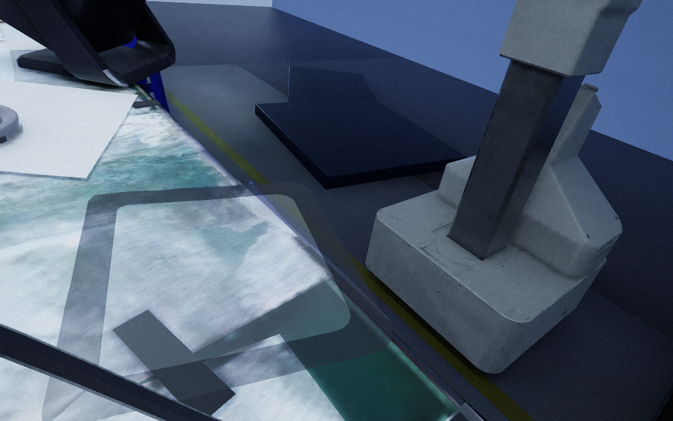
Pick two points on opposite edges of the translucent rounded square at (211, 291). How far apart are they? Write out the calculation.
True size ≈ 16.7 cm
Endpoints: (65, 301), (365, 282)
Size in the image = sqrt((365 - 65)^2 + (301 - 282)^2) = 301 px
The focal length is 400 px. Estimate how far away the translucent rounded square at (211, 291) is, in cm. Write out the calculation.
Distance = focal length * true size / size in the image = 400 * 16.7 / 301 = 22.2 cm
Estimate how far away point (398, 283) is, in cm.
115.6
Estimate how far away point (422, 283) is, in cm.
107.7
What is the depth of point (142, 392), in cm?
9.2
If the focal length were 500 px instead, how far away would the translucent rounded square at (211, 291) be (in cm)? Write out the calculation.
Distance = focal length * true size / size in the image = 500 * 16.7 / 301 = 27.7 cm
